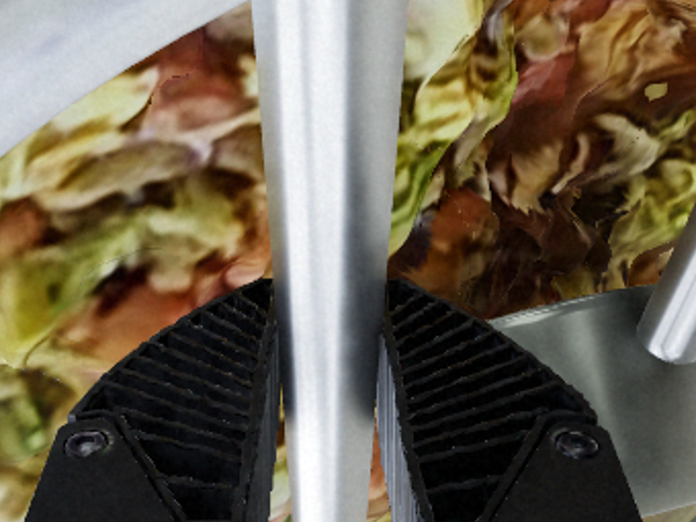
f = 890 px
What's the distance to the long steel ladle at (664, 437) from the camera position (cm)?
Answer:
27.3 centimetres
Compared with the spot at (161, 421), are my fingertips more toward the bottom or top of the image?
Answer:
top
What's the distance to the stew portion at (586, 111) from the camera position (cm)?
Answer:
34.1 centimetres
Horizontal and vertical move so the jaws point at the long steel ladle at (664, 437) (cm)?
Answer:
right by 10.3 centimetres, then down by 8.6 centimetres
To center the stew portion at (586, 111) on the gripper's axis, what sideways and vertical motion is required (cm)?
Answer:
right by 9.9 centimetres, then down by 1.2 centimetres
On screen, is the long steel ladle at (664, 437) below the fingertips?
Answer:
yes
